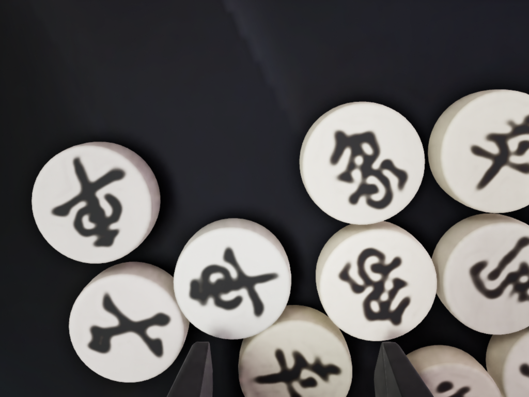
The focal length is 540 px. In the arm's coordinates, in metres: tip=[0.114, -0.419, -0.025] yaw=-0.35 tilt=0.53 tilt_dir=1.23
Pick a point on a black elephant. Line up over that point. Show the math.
Black elephant: pixel (384, 264)
Where the gripper would land: (293, 348)
Gap right in the image ≈ 0.019 m
Gap up in the image ≈ 0.020 m
Image right, in the arm's axes = (cos(yaw), sin(yaw)) = (cos(-0.35), sin(-0.35)) = (0.939, -0.343)
Image up, in the arm's axes = (-sin(yaw), cos(yaw)) = (0.343, 0.939)
Move = gap right × image right + gap up × image up = 0.019 × (0.939, -0.343) + 0.020 × (0.343, 0.939) = (0.025, 0.012) m
Target = tip + move = (0.114, -0.419) + (0.025, 0.012) = (0.139, -0.407) m
Length of the move = √(0.025² + 0.012²) = 0.028 m
Lined up before moving (within 0.02 m)? 0.028 ≥ 0.02, so no
